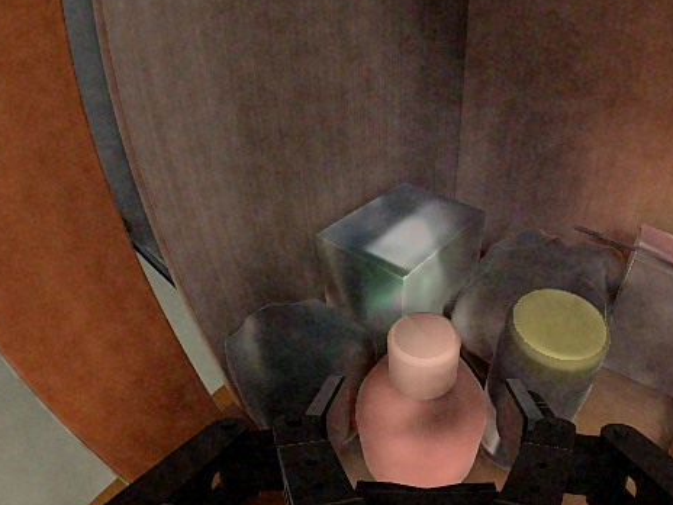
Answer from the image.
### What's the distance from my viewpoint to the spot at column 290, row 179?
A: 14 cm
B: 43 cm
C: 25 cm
C

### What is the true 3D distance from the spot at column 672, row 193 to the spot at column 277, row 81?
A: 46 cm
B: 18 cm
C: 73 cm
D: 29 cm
D

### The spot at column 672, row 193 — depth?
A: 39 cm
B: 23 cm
B

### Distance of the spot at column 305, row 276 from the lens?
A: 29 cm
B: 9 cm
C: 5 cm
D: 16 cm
A

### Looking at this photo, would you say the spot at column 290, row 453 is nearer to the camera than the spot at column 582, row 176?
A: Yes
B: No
A

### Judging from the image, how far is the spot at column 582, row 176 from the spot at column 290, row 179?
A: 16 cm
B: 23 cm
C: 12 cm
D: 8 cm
B

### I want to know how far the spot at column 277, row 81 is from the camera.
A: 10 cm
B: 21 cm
B

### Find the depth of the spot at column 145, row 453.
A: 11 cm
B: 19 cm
B

